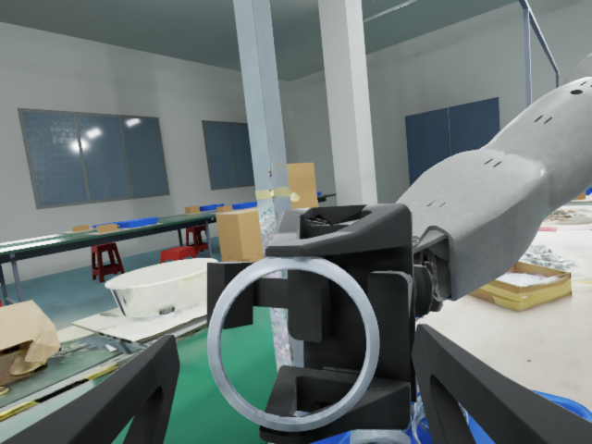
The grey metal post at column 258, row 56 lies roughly 35.7 centimetres from the fingertips.
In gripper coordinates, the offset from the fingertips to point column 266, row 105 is 3.1 centimetres left, 2.8 centimetres up and 33.2 centimetres forward.
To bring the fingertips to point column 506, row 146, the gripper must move 20.4 centimetres right, 0.1 centimetres up and 25.5 centimetres forward.
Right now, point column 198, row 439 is 43.9 centimetres from the gripper tips.
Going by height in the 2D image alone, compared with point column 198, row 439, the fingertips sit higher.
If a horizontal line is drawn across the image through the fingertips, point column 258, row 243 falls above it.
